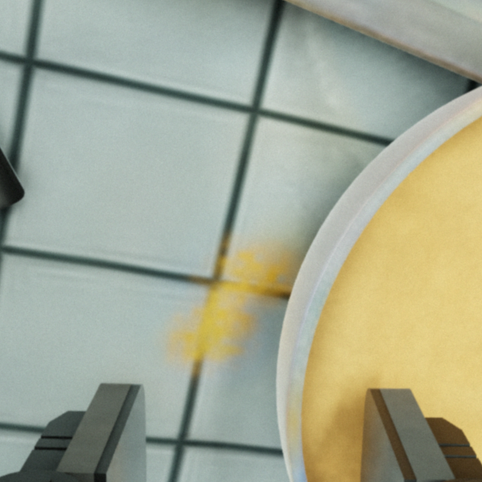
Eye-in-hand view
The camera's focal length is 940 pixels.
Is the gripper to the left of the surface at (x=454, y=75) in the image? Yes.
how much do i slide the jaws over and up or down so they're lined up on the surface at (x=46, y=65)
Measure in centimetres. You'd go 4.1cm to the left and 5.9cm up.
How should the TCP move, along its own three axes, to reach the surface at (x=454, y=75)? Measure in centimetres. It's 4.3cm to the right, 5.7cm up and 7.5cm forward in the gripper's frame.
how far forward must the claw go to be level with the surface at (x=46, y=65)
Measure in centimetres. Still 5.2cm.
